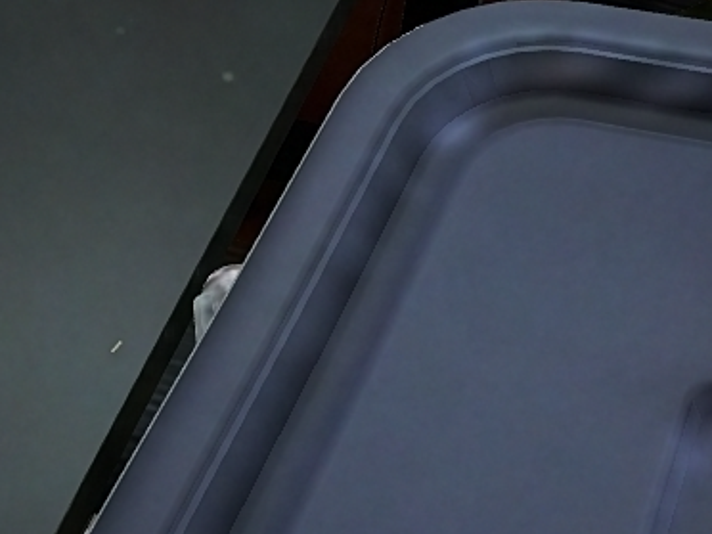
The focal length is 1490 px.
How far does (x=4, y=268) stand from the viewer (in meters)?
0.451

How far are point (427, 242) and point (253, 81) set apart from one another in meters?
0.244

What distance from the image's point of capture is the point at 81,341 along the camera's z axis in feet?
1.428

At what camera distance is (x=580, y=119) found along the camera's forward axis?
1.005 feet

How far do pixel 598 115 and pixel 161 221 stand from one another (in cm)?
19.8

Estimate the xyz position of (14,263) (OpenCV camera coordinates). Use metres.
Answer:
(-0.103, -0.001, 0.452)

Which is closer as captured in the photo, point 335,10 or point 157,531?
point 157,531

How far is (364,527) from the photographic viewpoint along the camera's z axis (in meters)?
0.249

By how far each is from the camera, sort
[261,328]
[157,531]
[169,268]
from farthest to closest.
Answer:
[169,268]
[261,328]
[157,531]

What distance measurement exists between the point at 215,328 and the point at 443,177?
0.200 feet

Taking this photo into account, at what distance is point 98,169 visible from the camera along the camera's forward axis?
48.3 centimetres

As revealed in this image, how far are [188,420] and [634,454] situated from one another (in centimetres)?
7.7

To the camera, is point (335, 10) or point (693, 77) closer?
point (693, 77)

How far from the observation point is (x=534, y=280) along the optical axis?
0.915 feet

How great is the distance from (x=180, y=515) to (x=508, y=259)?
0.080m

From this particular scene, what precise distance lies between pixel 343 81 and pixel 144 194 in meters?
1.181

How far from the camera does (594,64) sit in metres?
0.309

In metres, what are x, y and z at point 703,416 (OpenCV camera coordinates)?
(0.061, 0.026, 0.257)

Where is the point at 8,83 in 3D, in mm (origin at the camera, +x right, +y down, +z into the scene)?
(-117, -62, 506)

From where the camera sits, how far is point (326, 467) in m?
0.258

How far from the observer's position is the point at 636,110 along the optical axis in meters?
0.307

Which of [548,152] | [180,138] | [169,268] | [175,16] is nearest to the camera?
[548,152]

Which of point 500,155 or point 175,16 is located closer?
point 500,155
